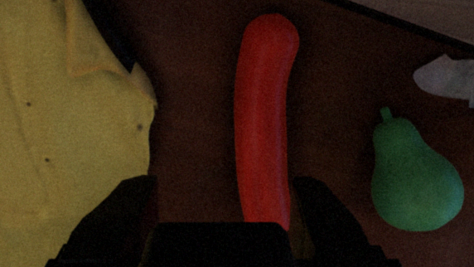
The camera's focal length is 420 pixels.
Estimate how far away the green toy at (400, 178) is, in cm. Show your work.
Real size ≈ 3.8 cm
Endpoints: (374, 205), (431, 149)
Size in the image = sqrt((431 - 374)^2 + (205 - 149)^2) = 80 px
Depth = focal length * real size / size in the image = 420 * 3.8 / 80 = 19.9 cm
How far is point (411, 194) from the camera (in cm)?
18.7
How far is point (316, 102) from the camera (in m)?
0.211
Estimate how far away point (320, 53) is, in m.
0.202
